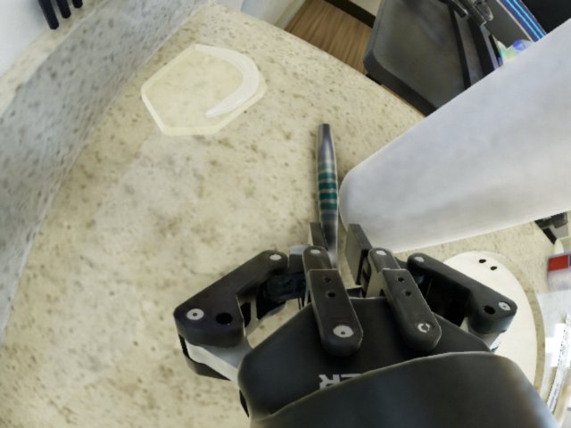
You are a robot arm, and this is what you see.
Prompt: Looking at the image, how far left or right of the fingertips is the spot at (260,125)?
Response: left: 0.048 metres

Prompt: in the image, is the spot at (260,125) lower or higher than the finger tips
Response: higher

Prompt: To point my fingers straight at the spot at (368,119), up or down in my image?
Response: up

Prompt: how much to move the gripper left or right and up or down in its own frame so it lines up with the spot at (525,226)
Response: right: 0.323 metres; down: 0.050 metres

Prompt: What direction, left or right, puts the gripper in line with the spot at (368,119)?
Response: right

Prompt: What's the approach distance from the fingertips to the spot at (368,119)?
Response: 0.090 metres

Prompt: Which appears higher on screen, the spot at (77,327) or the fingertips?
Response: the fingertips

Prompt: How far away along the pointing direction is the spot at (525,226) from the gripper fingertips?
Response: 0.131 metres

